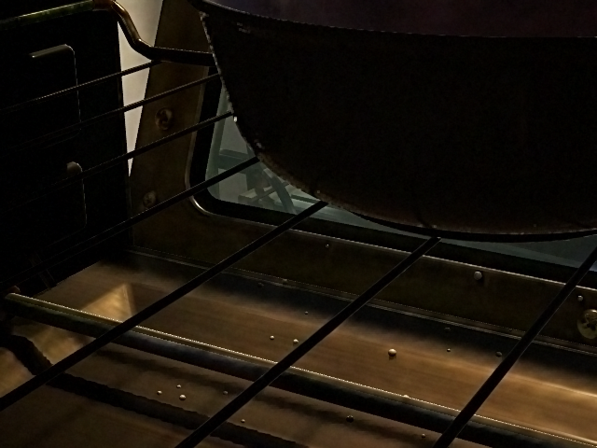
the wire rack at (81, 7) distance to camera (cm): 32.5
direct distance the wire rack at (81, 7)–the point at (48, 354) (cm): 10.4
real distance the point at (458, 67) to the point at (270, 58) (cm): 3.3
more distant of the point at (270, 58) / the point at (278, 401): point at (278, 401)
distance from camera to the point at (76, 266) (cm): 36.0
